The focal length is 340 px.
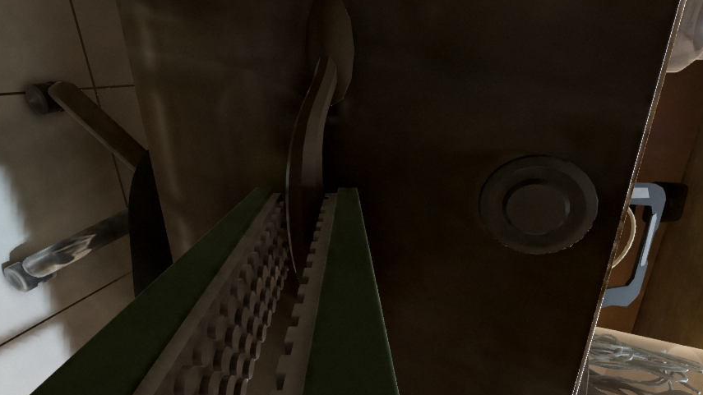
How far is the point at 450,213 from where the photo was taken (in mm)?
87

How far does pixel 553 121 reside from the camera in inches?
2.81

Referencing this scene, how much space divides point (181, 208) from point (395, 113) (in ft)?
0.29

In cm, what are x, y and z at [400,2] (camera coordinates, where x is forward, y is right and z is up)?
(7.5, 1.1, 4.4)

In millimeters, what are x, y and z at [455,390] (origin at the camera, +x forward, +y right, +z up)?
(106, 32, -59)

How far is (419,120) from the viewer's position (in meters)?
0.08

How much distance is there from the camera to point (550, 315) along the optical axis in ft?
0.28

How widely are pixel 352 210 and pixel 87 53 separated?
832 mm

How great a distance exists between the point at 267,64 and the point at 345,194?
44 millimetres

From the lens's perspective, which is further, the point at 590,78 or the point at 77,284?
the point at 77,284

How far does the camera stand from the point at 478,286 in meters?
0.09

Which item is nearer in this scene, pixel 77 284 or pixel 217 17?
pixel 217 17

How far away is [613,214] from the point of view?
0.239 feet

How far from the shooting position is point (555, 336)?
8.7 cm

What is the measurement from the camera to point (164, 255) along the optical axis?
491 mm

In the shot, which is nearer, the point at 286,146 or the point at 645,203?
the point at 286,146
